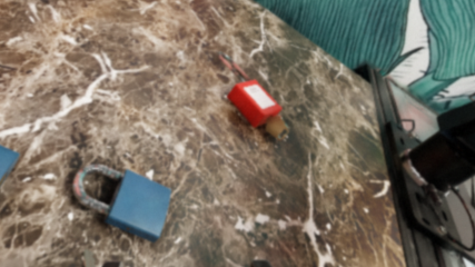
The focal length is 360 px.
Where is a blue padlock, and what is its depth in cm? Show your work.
Position in the image: (145, 207)
Edges: (74, 177), (165, 216)
Apparent size = sqrt((165 - 74)^2 + (216 - 177)^2) = 99 px
Physical size ≈ 6.1 cm
Distance from the camera = focal length * physical size / apparent size = 360 * 6.1 / 99 = 22.2 cm
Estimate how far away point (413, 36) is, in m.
0.68
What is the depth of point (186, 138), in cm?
30.9
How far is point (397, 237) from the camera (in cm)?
36.8
